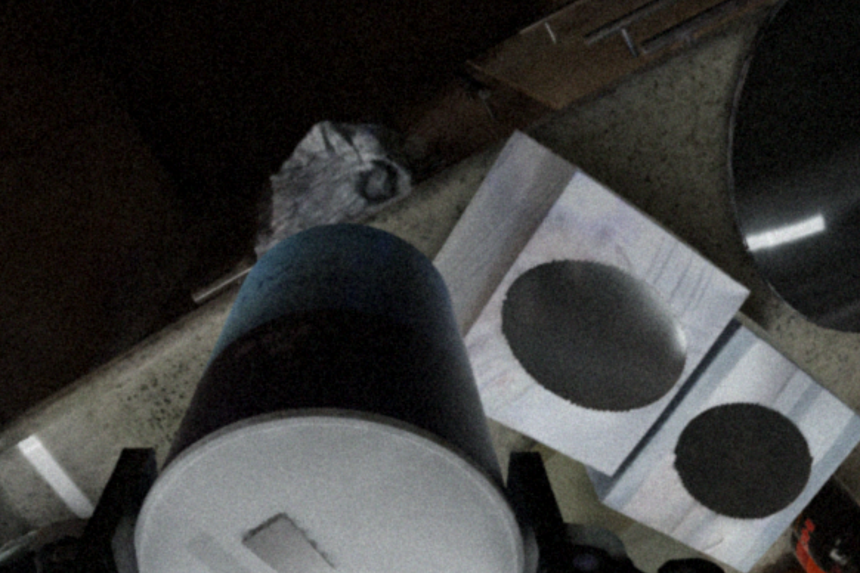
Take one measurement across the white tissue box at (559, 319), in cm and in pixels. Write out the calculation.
Actual size ≈ 11.2 cm
Endpoints: (493, 419), (635, 206)
Size in the image = √((635 - 493)² + (419 - 206)²) = 256 px
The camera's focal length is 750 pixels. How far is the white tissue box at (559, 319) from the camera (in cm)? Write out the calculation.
Distance = focal length · actual size / size in the image = 750 · 11.2 / 256 = 32.8 cm
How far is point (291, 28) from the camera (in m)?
1.195
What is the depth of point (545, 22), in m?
0.854
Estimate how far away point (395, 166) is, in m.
0.489
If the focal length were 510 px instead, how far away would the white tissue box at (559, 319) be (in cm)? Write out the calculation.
Distance = focal length · actual size / size in the image = 510 · 11.2 / 256 = 22.3 cm
